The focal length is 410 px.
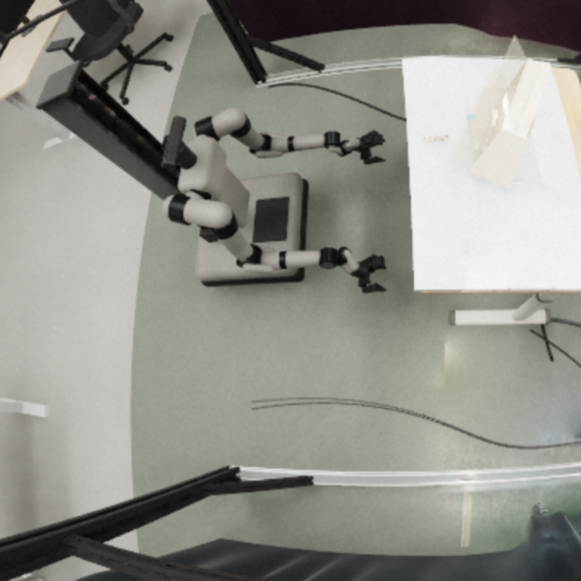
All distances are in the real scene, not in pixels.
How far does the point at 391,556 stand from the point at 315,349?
947 mm

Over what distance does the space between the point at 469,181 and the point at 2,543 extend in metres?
1.434

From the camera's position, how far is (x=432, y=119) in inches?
43.40

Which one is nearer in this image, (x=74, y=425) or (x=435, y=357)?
(x=435, y=357)

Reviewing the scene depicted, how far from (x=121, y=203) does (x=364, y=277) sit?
1.611 meters

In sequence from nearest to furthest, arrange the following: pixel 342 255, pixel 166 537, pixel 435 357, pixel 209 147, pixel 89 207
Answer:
1. pixel 209 147
2. pixel 342 255
3. pixel 435 357
4. pixel 166 537
5. pixel 89 207

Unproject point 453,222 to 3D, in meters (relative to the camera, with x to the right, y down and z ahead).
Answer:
(0.419, -0.186, 1.012)

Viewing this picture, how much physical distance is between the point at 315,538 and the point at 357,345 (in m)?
0.871

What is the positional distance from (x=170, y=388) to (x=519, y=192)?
169.9 centimetres

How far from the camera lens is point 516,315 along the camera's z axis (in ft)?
4.639

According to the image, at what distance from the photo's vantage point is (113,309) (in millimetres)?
2153

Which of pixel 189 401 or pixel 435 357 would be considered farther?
pixel 189 401

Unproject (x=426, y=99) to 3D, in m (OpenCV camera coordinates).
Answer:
(0.390, -0.594, 1.124)

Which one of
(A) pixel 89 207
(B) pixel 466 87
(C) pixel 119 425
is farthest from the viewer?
(A) pixel 89 207

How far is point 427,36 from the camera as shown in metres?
1.984

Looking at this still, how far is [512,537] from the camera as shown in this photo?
1297 millimetres

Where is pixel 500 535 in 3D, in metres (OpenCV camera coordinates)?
(0.837, 1.004, 1.315)

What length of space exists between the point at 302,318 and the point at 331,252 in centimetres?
46.9

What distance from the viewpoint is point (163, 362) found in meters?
1.966

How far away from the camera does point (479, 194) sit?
1008 millimetres

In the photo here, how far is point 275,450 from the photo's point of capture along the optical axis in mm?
1696

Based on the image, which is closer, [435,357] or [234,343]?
[435,357]

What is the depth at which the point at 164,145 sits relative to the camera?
1.163m
